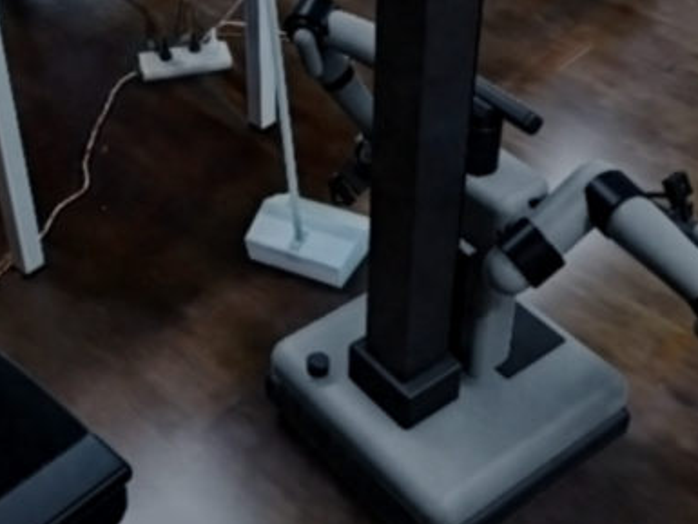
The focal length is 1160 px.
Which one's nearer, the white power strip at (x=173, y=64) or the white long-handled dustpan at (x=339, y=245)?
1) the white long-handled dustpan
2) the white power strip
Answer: 1
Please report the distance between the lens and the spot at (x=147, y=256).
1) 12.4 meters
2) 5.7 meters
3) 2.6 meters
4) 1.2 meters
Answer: 3
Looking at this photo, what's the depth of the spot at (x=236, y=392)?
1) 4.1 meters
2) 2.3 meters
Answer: 2
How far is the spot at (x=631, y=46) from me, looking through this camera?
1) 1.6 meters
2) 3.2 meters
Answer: 2
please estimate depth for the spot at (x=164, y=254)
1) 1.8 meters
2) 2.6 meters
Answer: 2
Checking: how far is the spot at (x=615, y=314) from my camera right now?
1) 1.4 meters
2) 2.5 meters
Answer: 2
